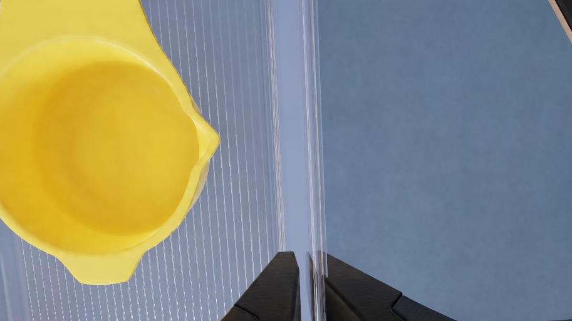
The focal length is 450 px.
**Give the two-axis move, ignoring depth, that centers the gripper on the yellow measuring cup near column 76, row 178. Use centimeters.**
8.1 to the left, 0.3 up

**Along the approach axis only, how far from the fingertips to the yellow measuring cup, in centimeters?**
7.8

